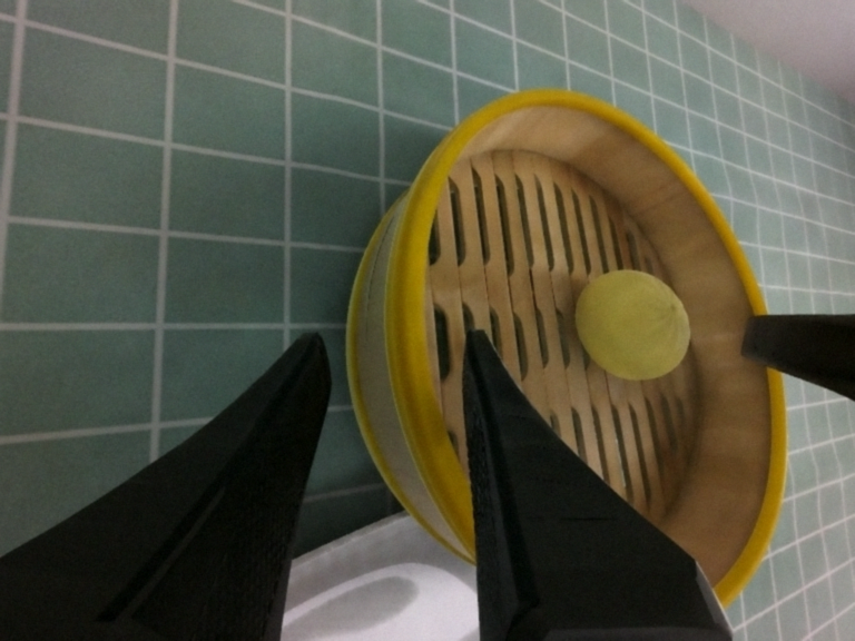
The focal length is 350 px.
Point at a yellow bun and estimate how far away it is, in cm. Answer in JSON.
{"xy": [638, 329], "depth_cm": 14.9}
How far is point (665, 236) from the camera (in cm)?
21.9
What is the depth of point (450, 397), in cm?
14.2
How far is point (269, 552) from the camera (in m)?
0.067
